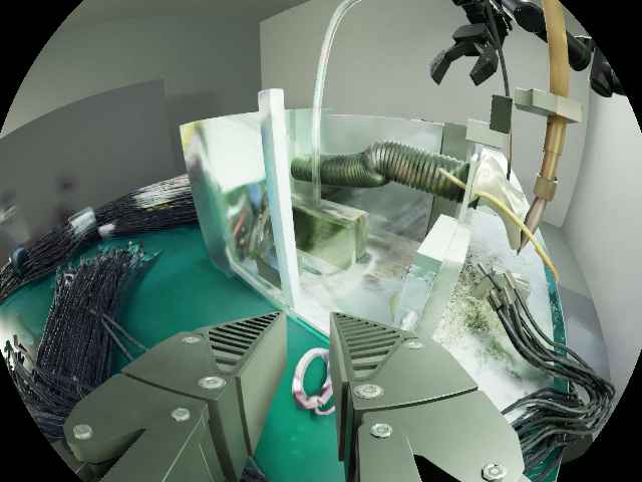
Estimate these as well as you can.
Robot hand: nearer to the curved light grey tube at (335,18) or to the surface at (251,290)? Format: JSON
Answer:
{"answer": "surface at (251,290)"}
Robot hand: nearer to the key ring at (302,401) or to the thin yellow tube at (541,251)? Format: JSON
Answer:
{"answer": "key ring"}
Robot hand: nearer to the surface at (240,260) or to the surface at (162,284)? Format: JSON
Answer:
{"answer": "surface at (240,260)"}
